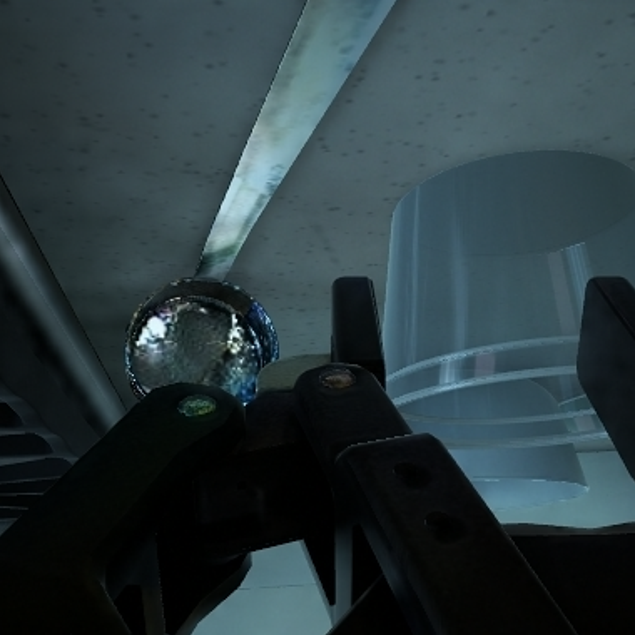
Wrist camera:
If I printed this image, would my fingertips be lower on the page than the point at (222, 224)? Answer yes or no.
Yes.
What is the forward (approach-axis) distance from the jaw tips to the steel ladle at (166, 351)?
About 16.6 centimetres along the axis.
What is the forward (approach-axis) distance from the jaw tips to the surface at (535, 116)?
About 9.7 centimetres along the axis.
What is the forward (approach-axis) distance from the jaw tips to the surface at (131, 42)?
About 6.8 centimetres along the axis.
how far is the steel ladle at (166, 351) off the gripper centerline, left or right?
9.1 centimetres left, more or less.
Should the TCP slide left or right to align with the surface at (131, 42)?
Left, that's it.
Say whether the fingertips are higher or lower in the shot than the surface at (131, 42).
The fingertips are lower in the shot.
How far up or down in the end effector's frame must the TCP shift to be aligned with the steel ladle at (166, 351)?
You'd move 8.8 centimetres down.
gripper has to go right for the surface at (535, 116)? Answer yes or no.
yes
